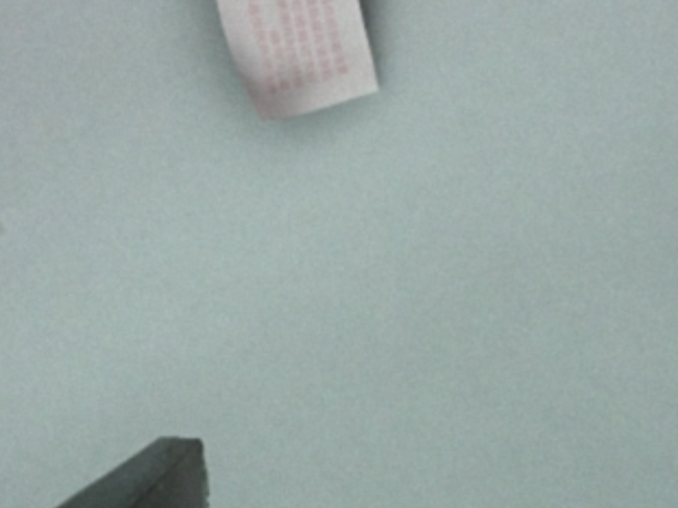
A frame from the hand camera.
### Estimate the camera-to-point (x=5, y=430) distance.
25.5 cm.

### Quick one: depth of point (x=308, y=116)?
24.1 cm.

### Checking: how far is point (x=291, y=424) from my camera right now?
25.1 cm.

